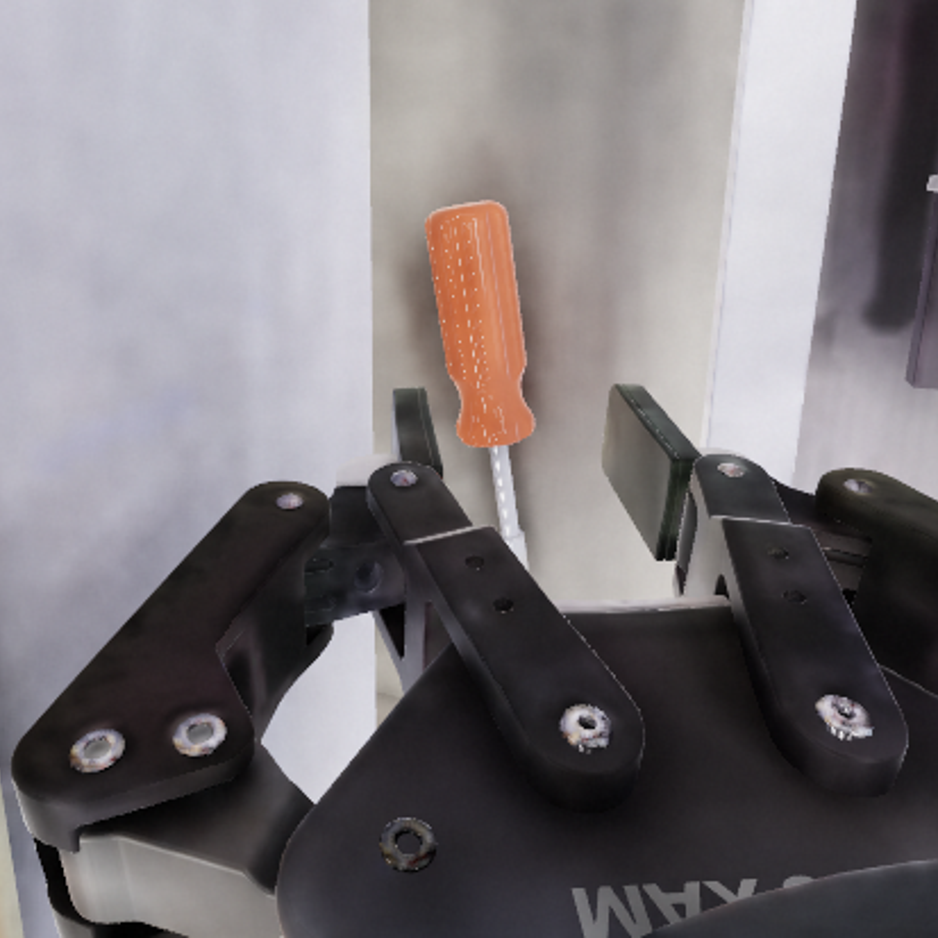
Where's point (387, 275) relative to the claw, left or right? Answer in a sentence.
With the gripper as reference, point (387, 275) sits to the left.

Where's point (532, 144) relative to the claw, left or right? Answer in a sentence.
With the gripper as reference, point (532, 144) sits to the right.

Where's point (521, 191) relative to the claw, left or right? Answer in a sentence.
With the gripper as reference, point (521, 191) sits to the right.

